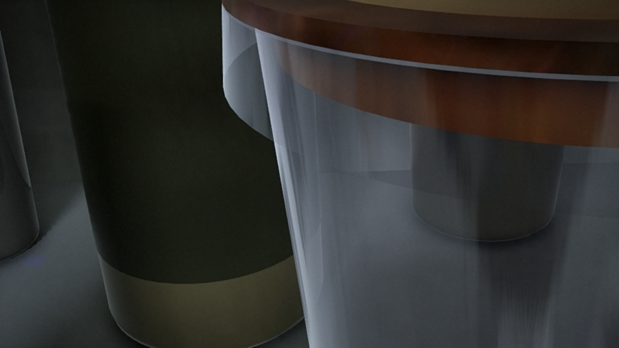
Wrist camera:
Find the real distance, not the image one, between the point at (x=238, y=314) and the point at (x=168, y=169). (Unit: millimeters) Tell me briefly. It comes to 53 millimetres.
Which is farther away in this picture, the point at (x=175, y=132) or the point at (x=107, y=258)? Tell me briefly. I'd go with the point at (x=107, y=258).
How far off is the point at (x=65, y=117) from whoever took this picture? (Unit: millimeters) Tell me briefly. Estimated at 342 millimetres.
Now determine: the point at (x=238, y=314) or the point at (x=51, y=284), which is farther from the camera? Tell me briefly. the point at (x=51, y=284)
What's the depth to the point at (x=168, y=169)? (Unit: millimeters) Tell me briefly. It's about 203 millimetres away.
